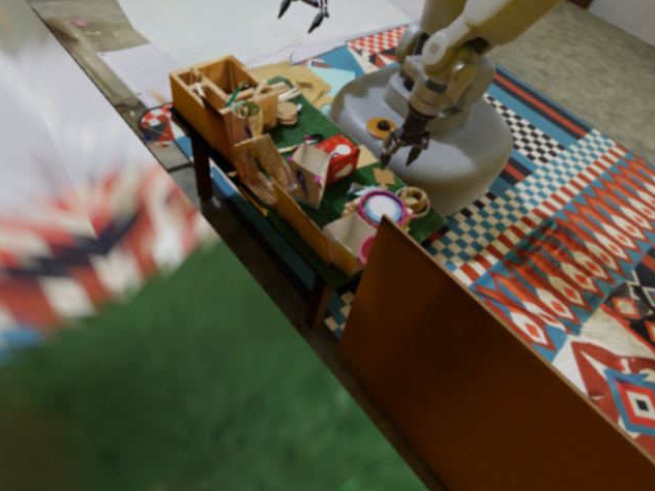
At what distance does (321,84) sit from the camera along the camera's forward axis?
5.835 ft

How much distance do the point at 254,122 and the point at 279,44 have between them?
1.18 metres

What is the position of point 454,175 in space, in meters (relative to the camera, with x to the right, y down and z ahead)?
(0.364, -0.201, 1.199)

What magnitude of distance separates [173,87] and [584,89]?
213.2 cm

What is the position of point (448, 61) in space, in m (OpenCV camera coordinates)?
(0.212, -0.323, 0.734)

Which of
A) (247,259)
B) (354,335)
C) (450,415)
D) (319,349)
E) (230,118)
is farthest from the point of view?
(247,259)

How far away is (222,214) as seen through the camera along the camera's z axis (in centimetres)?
132.9

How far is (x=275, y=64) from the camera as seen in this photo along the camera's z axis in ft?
6.03

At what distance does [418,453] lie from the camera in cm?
97.9

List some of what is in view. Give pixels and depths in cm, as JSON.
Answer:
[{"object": "large brown board", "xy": [399, 342], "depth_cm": 78.2}, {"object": "pink ribbon spool", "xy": [387, 193], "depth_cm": 94.0}]

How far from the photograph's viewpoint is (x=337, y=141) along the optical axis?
3.379 feet

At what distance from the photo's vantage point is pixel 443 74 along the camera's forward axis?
74.9 centimetres

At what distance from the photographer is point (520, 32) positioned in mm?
703

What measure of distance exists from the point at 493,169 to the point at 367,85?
18.98 inches

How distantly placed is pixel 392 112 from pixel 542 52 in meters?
1.67

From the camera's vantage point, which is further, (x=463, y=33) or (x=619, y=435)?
(x=463, y=33)

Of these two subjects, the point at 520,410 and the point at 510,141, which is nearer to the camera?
the point at 520,410

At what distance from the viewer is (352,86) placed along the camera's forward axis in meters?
1.36
